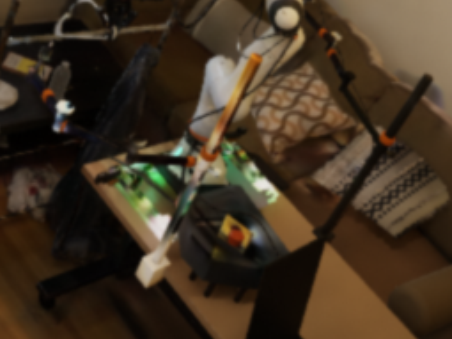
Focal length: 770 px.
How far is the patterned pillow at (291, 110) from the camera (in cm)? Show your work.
Physical size ≈ 38.8 cm
Opposite edges: (257, 126), (332, 92)
Size in pixels = √((332 − 257)² + (126 − 92)²) = 82 px
Distance from the camera = focal length × physical size / size in pixels = 770 × 38.8 / 82 = 364.3 cm
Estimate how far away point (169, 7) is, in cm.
397.0
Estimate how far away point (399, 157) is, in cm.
332.6
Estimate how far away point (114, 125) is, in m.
2.828
